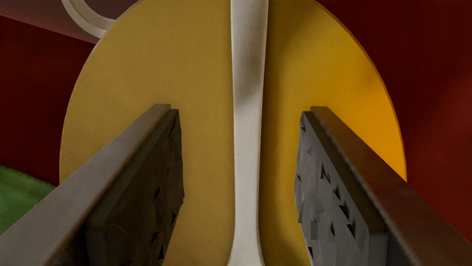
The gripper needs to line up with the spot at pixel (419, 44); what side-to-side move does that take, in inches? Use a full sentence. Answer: The TCP must translate sideways to align with the spot at pixel (419, 44), by 3.5 inches to the right.
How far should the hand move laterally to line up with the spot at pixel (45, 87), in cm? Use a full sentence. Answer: For the fingers to line up with the spot at pixel (45, 87), the hand should shift 10.2 centimeters to the left.
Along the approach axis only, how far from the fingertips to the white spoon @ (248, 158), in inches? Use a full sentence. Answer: The remaining forward travel before the fingers are even with the white spoon @ (248, 158) is 0.7 inches.
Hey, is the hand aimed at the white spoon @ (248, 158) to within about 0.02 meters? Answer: Yes
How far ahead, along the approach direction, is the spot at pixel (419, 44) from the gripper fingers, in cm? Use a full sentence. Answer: Along where the gripper points, the separation between its tips and the spot at pixel (419, 44) is 10.0 centimeters.
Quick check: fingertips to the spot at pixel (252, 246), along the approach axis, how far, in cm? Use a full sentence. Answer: The axial distance from the jaws to the spot at pixel (252, 246) is 1.1 centimeters.
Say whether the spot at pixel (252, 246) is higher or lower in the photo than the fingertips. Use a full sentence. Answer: In the photo, the spot at pixel (252, 246) appears lower than the fingertips.
